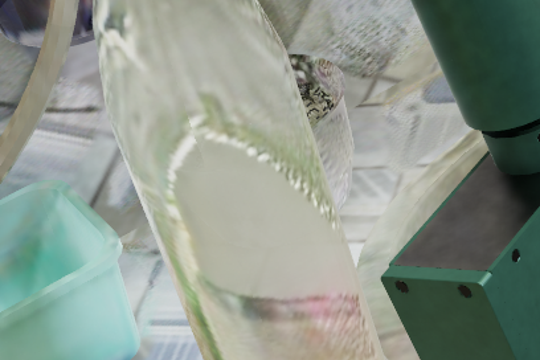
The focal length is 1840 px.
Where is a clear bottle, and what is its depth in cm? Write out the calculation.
Position in the image: (234, 101)
Edge pixels: (161, 252), (333, 197)
Span in pixels = sqrt((333 - 161)^2 + (252 - 197)^2) = 181 px
True span: about 7.4 cm
Depth = focal length * true span / span in pixels = 1840 * 7.4 / 181 = 75.2 cm
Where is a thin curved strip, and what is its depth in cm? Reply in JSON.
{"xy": [48, 72], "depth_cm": 84.1}
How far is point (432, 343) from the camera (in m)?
0.615
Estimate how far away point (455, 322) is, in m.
0.599
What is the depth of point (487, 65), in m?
0.596
